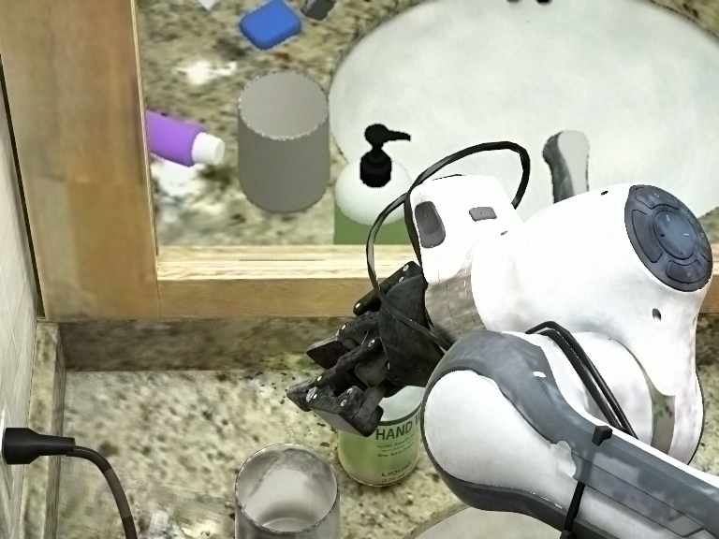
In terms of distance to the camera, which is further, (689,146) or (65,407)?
(65,407)

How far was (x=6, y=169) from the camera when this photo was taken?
4.926 ft

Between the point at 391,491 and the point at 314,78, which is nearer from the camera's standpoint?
the point at 314,78

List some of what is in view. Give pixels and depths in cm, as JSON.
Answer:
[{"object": "black power cord", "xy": [18, 444], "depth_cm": 141.8}]

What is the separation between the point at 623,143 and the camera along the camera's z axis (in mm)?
1534

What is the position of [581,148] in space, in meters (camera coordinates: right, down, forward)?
(0.168, -0.092, 1.537)

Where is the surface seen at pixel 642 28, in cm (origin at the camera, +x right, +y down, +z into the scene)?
(19.9, -17.0, 143.3)

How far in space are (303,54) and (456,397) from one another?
39.6cm

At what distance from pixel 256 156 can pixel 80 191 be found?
134 mm

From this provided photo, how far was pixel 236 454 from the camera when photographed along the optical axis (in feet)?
5.558

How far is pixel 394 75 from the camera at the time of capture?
1.465 metres

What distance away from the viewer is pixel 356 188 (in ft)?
5.145

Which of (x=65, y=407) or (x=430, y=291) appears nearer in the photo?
(x=430, y=291)

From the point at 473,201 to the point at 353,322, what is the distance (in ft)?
0.525

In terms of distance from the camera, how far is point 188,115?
4.901 feet

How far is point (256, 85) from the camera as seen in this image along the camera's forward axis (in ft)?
4.821

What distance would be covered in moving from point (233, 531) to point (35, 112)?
40.0 centimetres

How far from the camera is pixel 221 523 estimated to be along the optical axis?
1655mm
